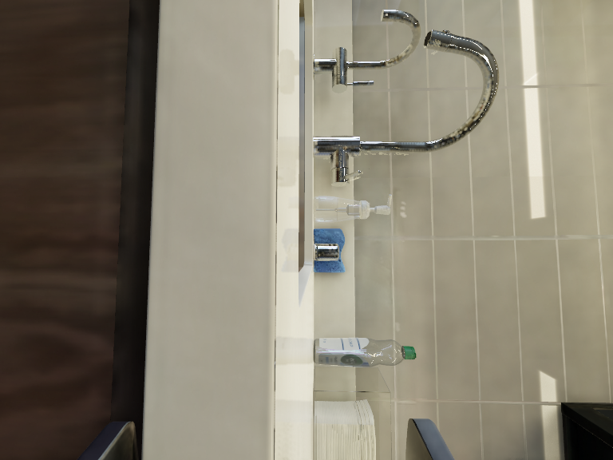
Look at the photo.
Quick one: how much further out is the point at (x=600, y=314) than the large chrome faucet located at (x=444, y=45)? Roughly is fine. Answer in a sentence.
It's 17 cm farther away.
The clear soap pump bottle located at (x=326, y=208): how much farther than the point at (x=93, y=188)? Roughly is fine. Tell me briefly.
Around 51 cm, I think.
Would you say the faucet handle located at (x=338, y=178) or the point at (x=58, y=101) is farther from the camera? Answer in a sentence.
My answer is the faucet handle located at (x=338, y=178).
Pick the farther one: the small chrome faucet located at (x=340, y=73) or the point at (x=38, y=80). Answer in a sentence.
The small chrome faucet located at (x=340, y=73) lies farther out.
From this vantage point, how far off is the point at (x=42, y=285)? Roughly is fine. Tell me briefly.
Roughly 9 cm.
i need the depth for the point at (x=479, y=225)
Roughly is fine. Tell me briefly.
About 67 cm from the camera.
